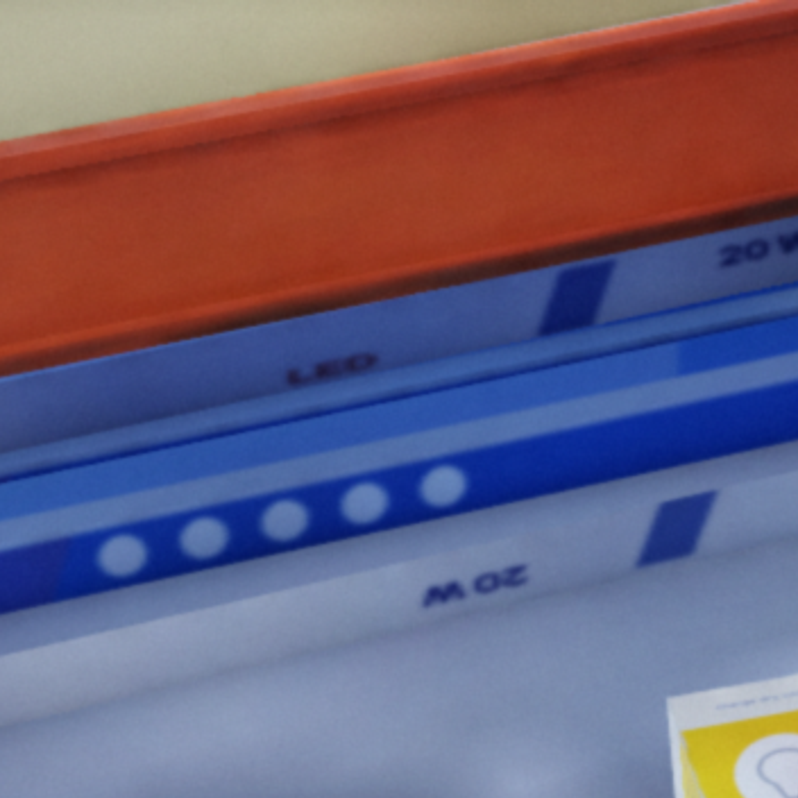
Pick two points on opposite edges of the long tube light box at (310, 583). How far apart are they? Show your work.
Real size ≈ 3.8 cm
Edge pixels: (302, 548), (325, 650)
Apparent size = sqrt((325 - 302)^2 + (650 - 548)^2) = 105 px
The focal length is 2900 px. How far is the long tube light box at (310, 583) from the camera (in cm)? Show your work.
Depth = focal length * real size / apparent size = 2900 * 3.8 / 105 = 105.0 cm
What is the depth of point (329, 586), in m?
1.055
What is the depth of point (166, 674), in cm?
105.4
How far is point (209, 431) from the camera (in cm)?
109.2
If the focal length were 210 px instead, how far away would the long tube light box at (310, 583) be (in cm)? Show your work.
Depth = focal length * real size / apparent size = 210 * 3.8 / 105 = 7.6 cm
